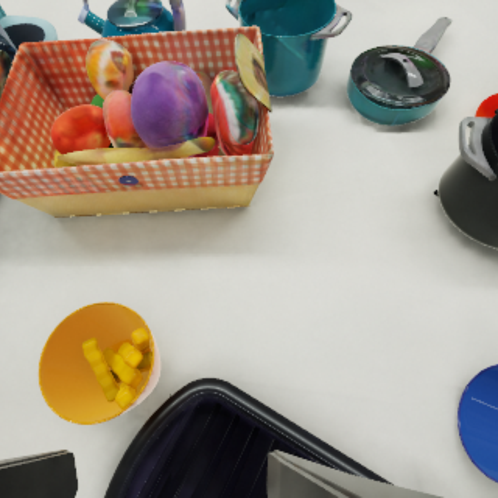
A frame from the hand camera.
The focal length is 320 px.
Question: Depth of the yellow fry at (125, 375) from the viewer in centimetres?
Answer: Roughly 24.5 centimetres.

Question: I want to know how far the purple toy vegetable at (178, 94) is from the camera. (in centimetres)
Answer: Estimated at 28.0 centimetres.

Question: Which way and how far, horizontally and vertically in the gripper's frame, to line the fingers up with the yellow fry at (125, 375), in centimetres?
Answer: It's 6.0 centimetres left and 8.4 centimetres down in the gripper's frame.

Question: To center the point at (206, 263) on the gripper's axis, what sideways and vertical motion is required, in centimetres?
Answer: The in-plane displacement from the gripper axis to the point at (206, 263) amounts to 0.3 centimetres left and 2.8 centimetres down.

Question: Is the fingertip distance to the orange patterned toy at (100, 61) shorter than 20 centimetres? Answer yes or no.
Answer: No.

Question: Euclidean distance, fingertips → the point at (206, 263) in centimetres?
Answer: Looks like 25.4 centimetres.

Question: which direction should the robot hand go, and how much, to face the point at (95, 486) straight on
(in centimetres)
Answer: I'd say 8.5 centimetres left and 17.1 centimetres down.

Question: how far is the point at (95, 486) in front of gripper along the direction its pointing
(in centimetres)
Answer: 13.3 centimetres forward.

